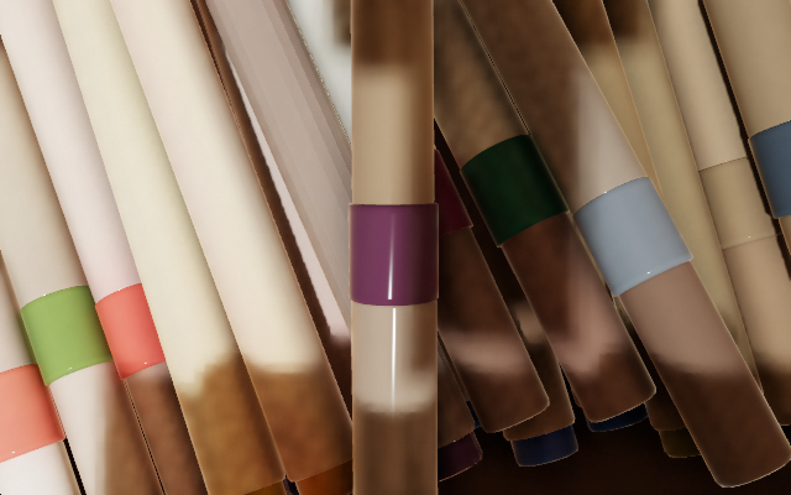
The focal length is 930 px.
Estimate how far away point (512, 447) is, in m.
0.133
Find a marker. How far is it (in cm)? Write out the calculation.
Location: (398, 300)
Opposite edges: (348, 247), (438, 247)
Size in the image = 438 − 348 = 90 px
True size ≈ 1.1 cm
Distance = focal length × true size / size in the image = 930 × 1.1 / 90 = 11.4 cm
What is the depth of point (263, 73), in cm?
12.5
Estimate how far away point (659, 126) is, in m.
0.131
